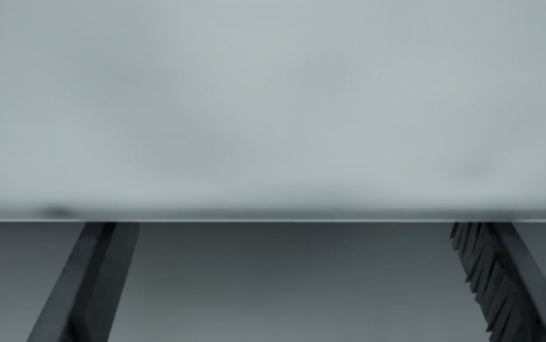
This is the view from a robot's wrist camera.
Is the distance from the camera to the spot at (234, 329) smaller than the distance from the camera to the spot at (77, 149)?
(A) Yes
(B) No
B
The spot at (515, 183) is less than 8.3 centimetres from camera, true?
(A) No
(B) Yes
A
How far away from the viewer does the spot at (40, 223) sit?
(A) 21 centimetres
(B) 39 centimetres
A
Please report how much more distance separates the camera from the spot at (359, 314) than from the spot at (289, 197).
(A) 11 centimetres
(B) 17 centimetres
B
What is the distance between the spot at (40, 223) and the spot at (234, 329), measured point to point?
(A) 21 centimetres
(B) 31 centimetres
(C) 14 centimetres
(D) 45 centimetres
C
I want to know how far the spot at (515, 183) is from the spot at (289, 197).
(A) 17 centimetres
(B) 31 centimetres
(C) 9 centimetres
(D) 5 centimetres
D
